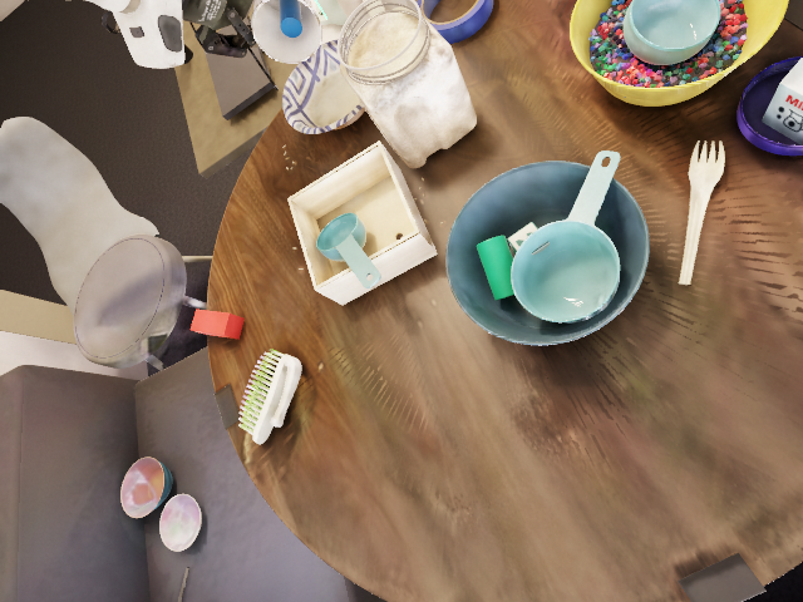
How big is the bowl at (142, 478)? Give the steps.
Physical span ~ 19.0 cm
Edges: (123, 508), (165, 466)
Span in the image = sqrt((165 - 123)**2 + (508 - 466)**2) = 59 px
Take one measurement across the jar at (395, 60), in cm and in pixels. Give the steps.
Physical span ~ 17.1 cm
Edges: (357, 7), (454, 143)
Span in the image = sqrt((454 - 357)**2 + (143 - 7)**2) = 167 px
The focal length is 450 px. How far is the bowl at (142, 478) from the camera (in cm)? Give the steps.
Distance = focal length * physical span / span in the image = 450 * 19.0 / 59 = 144.9 cm
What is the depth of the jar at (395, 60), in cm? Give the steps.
Distance = focal length * physical span / span in the image = 450 * 17.1 / 167 = 46.1 cm
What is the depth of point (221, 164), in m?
1.10
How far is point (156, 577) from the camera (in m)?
1.38
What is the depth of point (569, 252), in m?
0.44
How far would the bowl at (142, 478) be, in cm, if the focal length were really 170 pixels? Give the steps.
Distance = focal length * physical span / span in the image = 170 * 19.0 / 59 = 54.7 cm
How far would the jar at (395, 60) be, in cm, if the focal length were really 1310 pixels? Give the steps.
Distance = focal length * physical span / span in the image = 1310 * 17.1 / 167 = 134.1 cm
